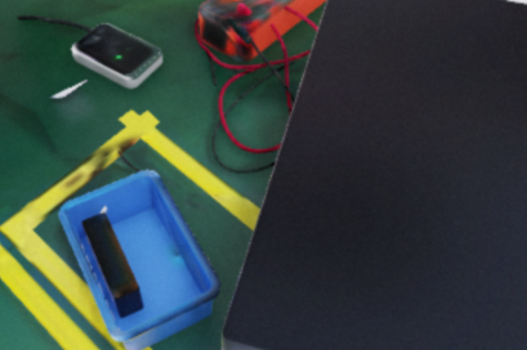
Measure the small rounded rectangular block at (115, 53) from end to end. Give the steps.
True span ≈ 10.1 cm
Endpoints: (82, 37), (152, 72)
Apparent span = √((152 − 82)² + (72 − 37)²) = 78 px
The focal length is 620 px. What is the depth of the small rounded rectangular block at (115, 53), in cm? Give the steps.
Distance from the camera = focal length × true span ÷ apparent span = 620 × 10.1 ÷ 78 = 80.3 cm
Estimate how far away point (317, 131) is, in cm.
46.7
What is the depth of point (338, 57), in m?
0.52
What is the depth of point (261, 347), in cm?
36.6
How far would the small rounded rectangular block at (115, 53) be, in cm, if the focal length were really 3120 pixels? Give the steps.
Distance from the camera = focal length × true span ÷ apparent span = 3120 × 10.1 ÷ 78 = 404.0 cm
